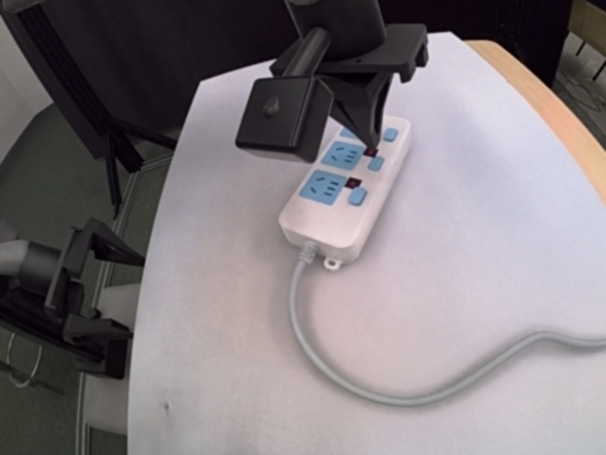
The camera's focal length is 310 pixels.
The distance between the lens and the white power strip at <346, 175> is 27cm.
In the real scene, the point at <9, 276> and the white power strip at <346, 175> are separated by 38cm, point to point.
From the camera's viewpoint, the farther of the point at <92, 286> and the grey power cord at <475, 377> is the point at <92, 286>.
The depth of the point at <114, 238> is 31cm.
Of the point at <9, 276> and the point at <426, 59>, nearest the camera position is the point at <426, 59>.
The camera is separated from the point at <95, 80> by 130cm.
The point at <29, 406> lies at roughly 85cm from the camera.
